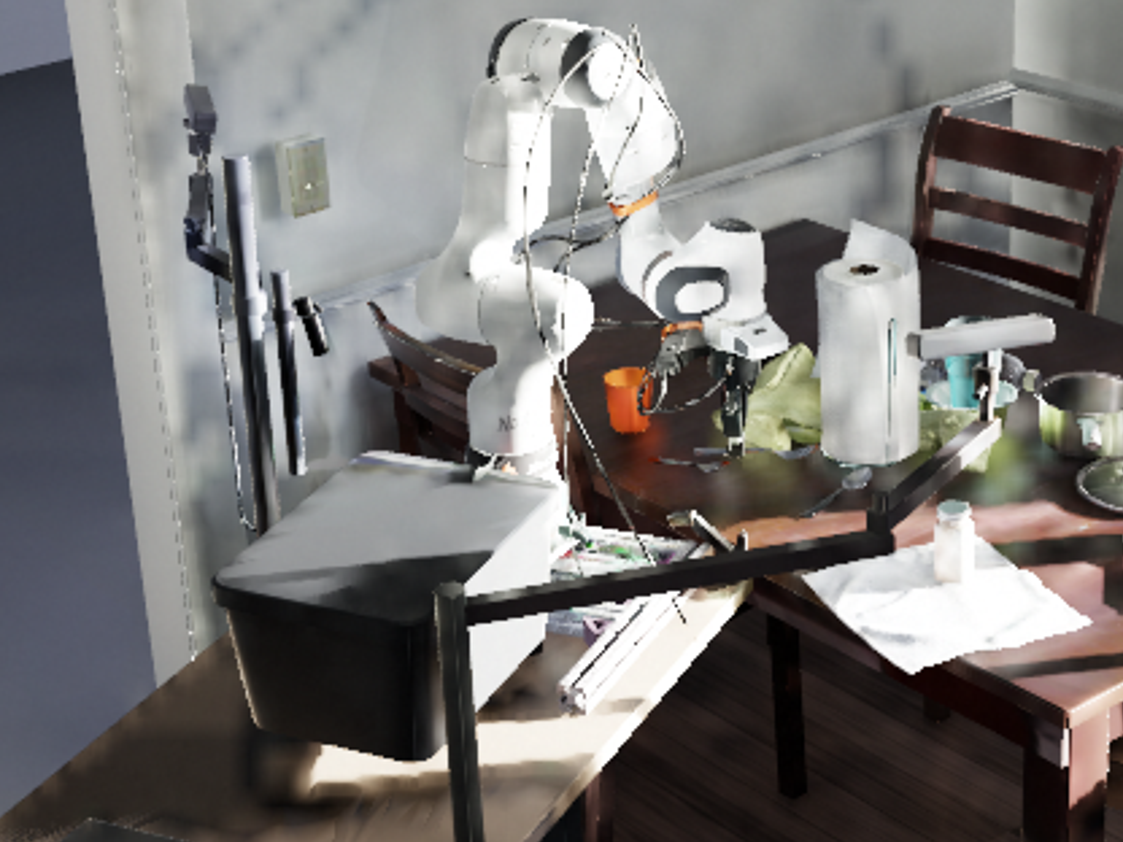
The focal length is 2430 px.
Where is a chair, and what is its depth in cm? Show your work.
Position in the image: (981, 138)
Edge pixels: (997, 274), (1030, 132)
Size in pixels = √((1030 - 997)² + (274 - 132)²) = 146 px
Real size ≈ 27.1 cm
Depth = focal length × real size / size in pixels = 2430 × 27.1 / 146 = 451.0 cm
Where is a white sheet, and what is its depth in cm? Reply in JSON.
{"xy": [894, 627], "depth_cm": 314.8}
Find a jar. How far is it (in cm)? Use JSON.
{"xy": [948, 565], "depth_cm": 323.8}
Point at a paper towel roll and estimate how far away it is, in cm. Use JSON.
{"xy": [875, 265], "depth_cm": 355.2}
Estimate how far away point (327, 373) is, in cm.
405.3
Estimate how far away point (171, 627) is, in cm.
409.2
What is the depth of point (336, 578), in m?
2.830
